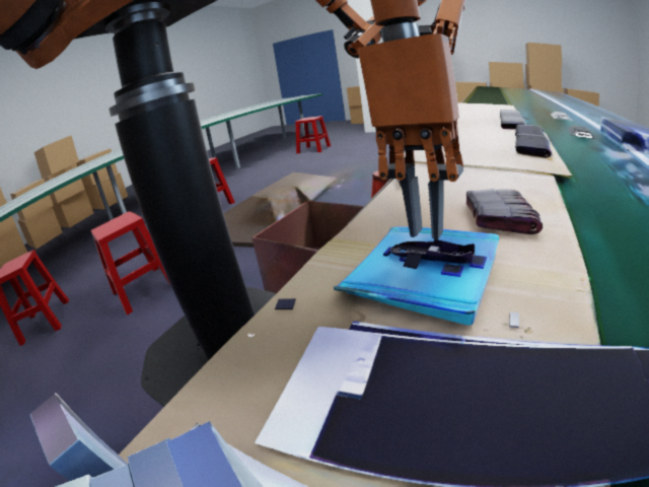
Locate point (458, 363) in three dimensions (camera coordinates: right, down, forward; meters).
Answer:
(0.112, 0.100, 0.243)

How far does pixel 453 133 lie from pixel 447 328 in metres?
0.182

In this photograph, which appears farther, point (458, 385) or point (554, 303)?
point (554, 303)

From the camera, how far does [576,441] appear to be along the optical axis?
0.150 m

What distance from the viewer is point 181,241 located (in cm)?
54.7

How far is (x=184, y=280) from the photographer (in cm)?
58.5

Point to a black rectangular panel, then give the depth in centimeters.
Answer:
(437, 336), 27.8 centimeters

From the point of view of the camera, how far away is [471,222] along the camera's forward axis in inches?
18.17

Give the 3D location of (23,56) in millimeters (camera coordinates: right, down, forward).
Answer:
(-233, -145, 145)

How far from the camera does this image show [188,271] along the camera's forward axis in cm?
57.6

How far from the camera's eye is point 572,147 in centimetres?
83.2

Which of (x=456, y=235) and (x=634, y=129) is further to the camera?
(x=634, y=129)

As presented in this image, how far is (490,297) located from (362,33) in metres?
0.714

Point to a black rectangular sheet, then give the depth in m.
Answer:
(499, 406), 0.198 m

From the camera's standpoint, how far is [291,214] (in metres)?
1.341

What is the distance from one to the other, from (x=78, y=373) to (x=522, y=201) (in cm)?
185.8

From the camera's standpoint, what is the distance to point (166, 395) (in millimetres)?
652

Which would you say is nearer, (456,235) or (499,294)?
(499,294)

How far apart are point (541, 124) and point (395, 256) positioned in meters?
1.350
